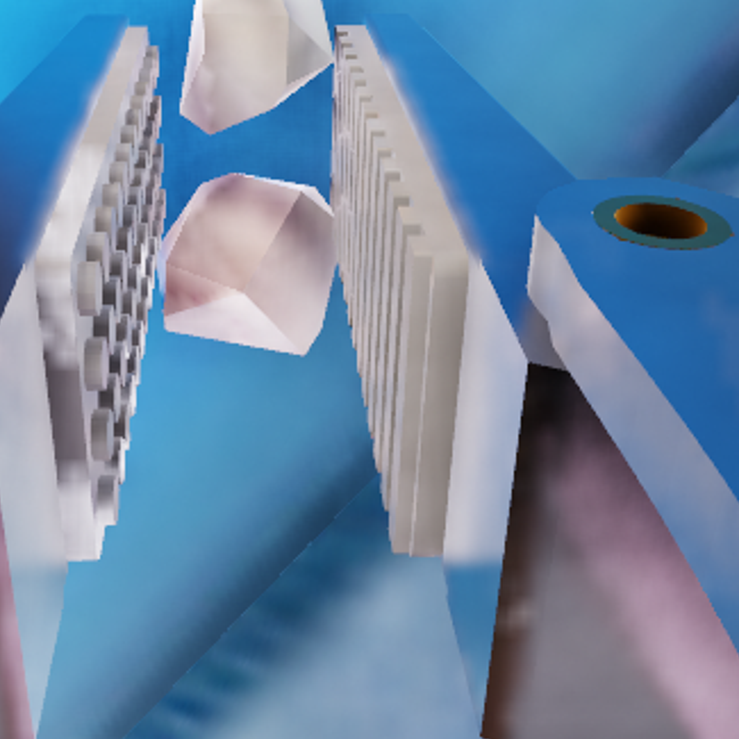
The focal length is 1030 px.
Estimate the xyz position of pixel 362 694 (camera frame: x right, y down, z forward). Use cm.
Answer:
(-0.2, 4.4, 14.9)

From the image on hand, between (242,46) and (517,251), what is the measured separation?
42 mm

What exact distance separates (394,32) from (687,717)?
0.207ft

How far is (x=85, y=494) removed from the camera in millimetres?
63

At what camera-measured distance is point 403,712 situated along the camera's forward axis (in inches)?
5.57

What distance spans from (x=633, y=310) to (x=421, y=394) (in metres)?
0.02

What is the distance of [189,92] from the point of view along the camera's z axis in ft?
0.30

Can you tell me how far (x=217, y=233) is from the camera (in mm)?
104

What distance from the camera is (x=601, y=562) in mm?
52

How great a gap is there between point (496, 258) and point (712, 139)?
0.09 meters

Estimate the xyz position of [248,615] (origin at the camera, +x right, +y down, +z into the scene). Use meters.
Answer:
(-0.021, 0.040, 0.175)

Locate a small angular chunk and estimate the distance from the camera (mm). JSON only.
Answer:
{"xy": [223, 289], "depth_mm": 105}

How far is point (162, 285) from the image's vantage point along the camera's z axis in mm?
110

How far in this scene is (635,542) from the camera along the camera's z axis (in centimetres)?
5.1

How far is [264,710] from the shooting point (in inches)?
6.46
